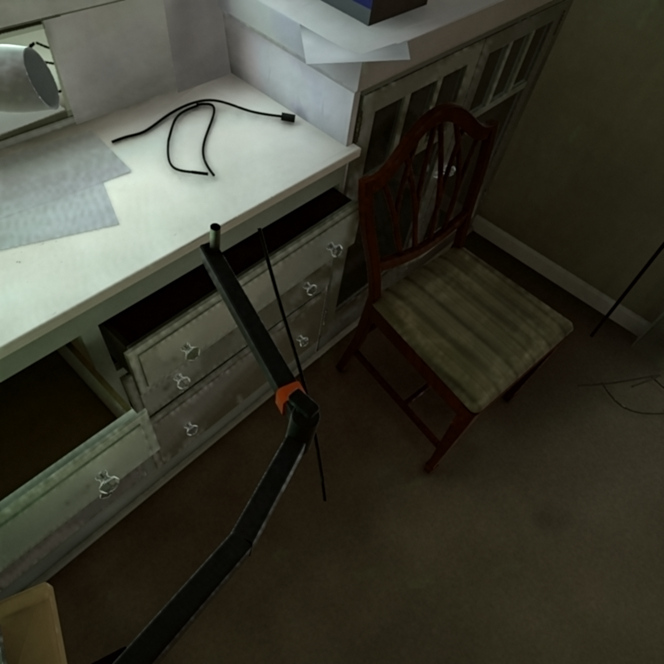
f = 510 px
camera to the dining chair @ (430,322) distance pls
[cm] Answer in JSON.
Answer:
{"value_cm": 140}
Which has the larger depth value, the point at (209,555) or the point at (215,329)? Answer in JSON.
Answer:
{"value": "point at (209,555)"}
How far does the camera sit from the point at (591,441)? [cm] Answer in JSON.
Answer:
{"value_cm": 178}
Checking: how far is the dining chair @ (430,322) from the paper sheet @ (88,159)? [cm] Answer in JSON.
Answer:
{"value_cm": 91}
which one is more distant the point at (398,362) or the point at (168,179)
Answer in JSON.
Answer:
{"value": "point at (398,362)"}
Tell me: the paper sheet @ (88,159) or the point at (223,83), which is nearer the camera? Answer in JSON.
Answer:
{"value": "paper sheet @ (88,159)"}
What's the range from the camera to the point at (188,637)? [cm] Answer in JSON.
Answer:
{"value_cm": 129}
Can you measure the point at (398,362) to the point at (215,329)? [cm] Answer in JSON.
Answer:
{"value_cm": 97}
